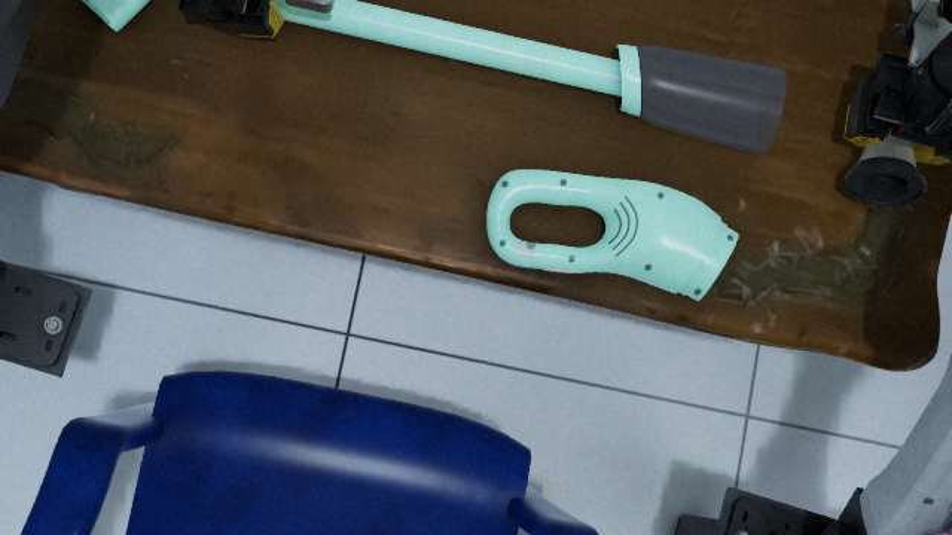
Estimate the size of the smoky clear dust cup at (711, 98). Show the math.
Real size ~ 14.5 cm
Endpoints: (622, 81), (782, 113)
Apparent size = sqrt((782 - 622)**2 + (113 - 81)**2) = 163 px
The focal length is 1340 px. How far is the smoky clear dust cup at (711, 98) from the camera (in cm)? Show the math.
Depth = focal length * real size / apparent size = 1340 * 14.5 / 163 = 119.2 cm
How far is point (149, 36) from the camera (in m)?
1.208
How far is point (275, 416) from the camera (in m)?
1.179
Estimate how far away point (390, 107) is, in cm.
122.6
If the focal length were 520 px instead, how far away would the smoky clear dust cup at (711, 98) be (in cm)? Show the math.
Depth = focal length * real size / apparent size = 520 * 14.5 / 163 = 46.3 cm
